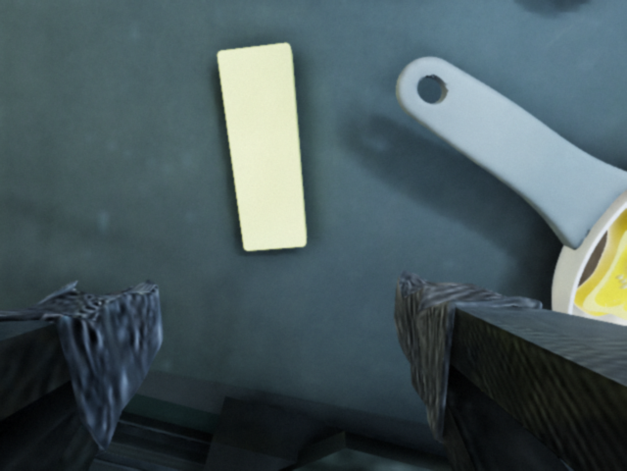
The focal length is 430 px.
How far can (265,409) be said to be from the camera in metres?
0.192

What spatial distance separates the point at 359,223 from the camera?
18.3cm

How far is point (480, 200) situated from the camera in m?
0.180

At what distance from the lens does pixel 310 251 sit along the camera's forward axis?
187 mm

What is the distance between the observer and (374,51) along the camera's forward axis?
0.535 ft

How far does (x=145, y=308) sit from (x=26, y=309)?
0.020m

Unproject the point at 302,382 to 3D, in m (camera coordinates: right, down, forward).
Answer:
(-0.005, 0.071, 0.207)

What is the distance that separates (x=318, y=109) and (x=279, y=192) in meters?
0.036

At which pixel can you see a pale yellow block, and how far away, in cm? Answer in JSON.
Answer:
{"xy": [263, 216], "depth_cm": 17.1}

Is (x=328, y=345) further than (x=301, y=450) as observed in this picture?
Yes

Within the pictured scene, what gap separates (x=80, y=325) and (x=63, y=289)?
0.48 inches

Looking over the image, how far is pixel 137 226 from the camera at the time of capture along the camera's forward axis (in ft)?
0.605

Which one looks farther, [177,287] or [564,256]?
[177,287]

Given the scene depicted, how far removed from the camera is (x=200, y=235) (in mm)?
185

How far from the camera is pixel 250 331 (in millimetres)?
199

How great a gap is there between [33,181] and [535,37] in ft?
0.679

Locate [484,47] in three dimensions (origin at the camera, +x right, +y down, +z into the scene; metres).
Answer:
(0.065, -0.071, 0.162)

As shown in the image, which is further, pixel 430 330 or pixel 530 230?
pixel 530 230
